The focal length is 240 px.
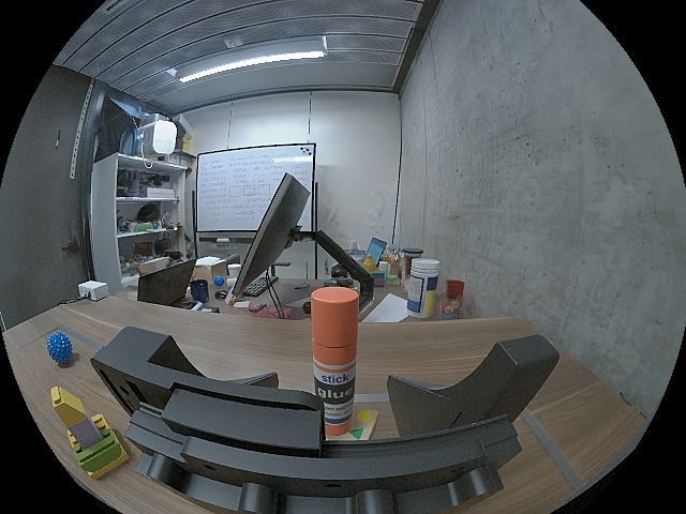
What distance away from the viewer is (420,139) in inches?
61.83

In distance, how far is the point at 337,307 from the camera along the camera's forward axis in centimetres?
11.6

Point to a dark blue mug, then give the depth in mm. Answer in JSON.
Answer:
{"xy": [198, 295], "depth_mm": 876}

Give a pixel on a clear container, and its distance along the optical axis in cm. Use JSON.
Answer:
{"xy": [453, 306], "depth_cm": 76.8}

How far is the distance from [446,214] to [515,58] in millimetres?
826

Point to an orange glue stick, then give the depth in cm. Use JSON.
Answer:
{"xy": [336, 375], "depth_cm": 12.4}

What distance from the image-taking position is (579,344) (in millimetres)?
306

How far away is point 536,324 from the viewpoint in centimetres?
46.4

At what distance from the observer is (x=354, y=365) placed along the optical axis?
0.130 meters

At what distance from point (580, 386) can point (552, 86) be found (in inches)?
26.25

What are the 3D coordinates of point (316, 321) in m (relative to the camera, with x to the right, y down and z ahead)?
(-0.014, 0.034, 0.121)

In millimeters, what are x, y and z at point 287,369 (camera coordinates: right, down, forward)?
(-93, 190, 367)

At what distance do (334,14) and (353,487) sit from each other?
179.3 cm

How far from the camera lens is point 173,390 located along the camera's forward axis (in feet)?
0.109

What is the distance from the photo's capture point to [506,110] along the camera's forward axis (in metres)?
0.551

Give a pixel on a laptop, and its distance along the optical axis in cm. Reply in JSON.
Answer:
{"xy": [179, 277], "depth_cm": 82.8}

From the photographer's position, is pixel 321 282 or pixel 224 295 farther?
pixel 321 282

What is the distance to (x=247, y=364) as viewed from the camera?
0.370m

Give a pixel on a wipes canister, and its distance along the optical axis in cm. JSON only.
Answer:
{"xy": [418, 278], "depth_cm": 82.4}

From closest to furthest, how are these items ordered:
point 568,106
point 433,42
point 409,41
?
1. point 568,106
2. point 433,42
3. point 409,41

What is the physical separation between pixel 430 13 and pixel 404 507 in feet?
5.895

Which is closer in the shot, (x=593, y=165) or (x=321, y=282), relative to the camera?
(x=593, y=165)
